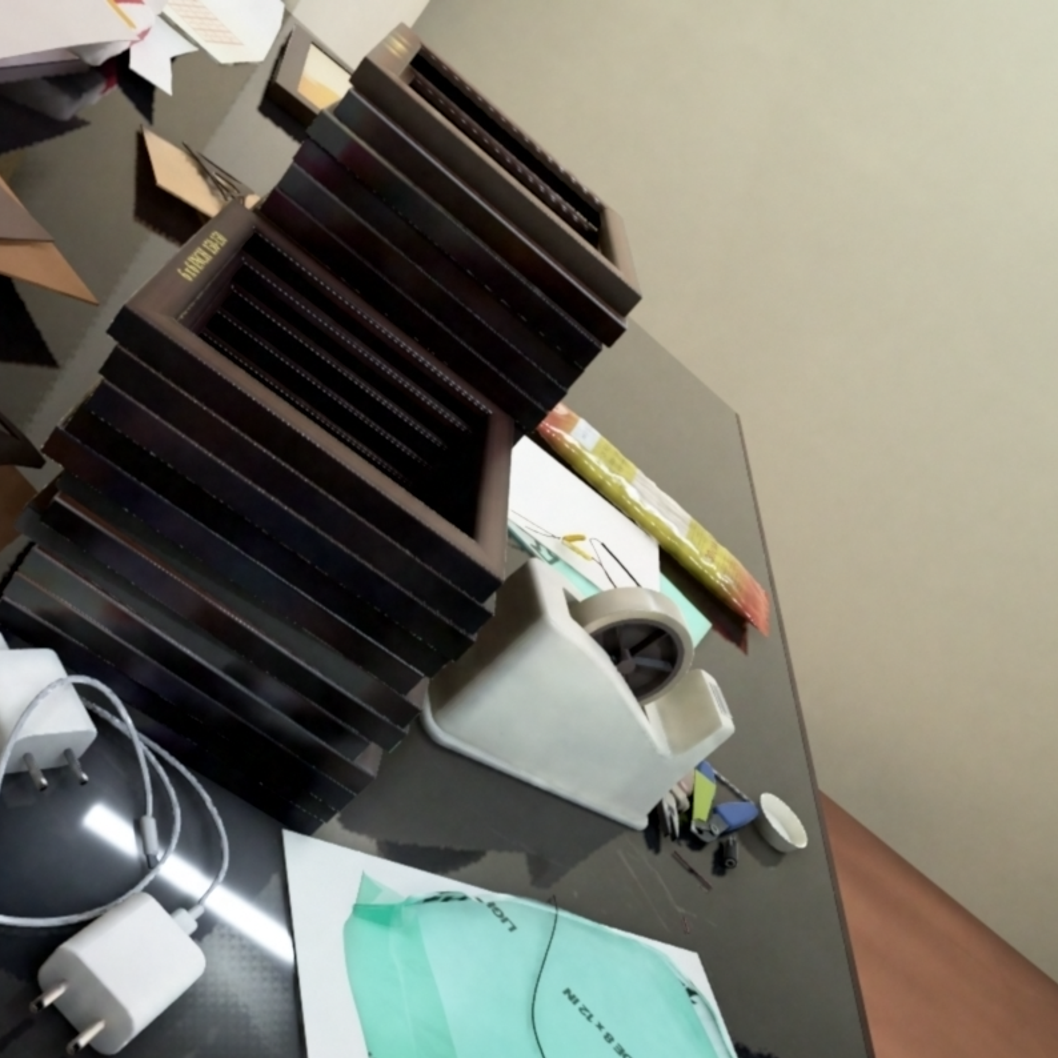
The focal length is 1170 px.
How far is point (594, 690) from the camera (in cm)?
71.6
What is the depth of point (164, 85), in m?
1.141
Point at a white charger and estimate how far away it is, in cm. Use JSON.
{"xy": [124, 945], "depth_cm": 43.0}
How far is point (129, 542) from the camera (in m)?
0.488
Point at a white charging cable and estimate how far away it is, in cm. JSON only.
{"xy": [157, 865], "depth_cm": 49.2}
